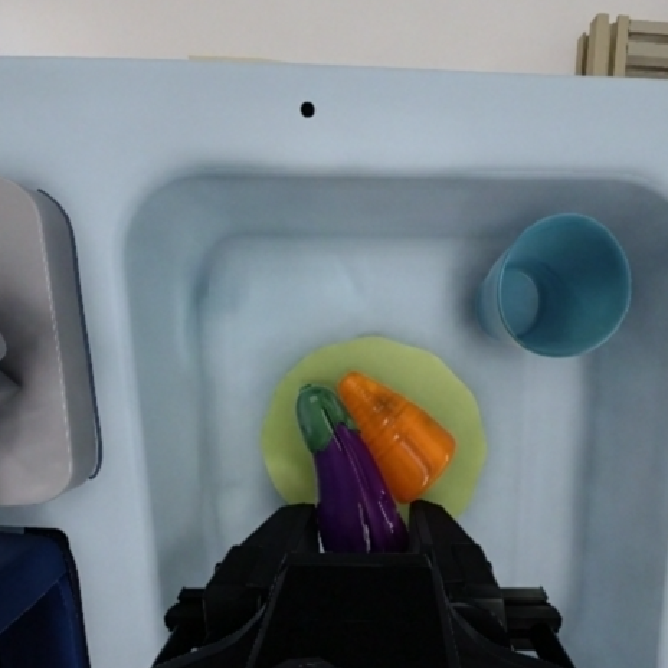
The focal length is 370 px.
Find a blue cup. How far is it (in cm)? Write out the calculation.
Pixel: (588, 300)
Edge pixels: (511, 246), (606, 341)
Apparent span = √((606 − 511)² + (341 − 246)²) = 134 px
Actual span ≈ 4.2 cm
Distance = focal length × actual span / apparent span = 370 × 4.2 / 134 = 11.6 cm
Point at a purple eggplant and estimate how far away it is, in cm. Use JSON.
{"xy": [331, 436], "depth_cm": 11.9}
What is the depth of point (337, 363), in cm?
14.2
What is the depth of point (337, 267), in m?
0.144
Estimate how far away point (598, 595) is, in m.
0.145
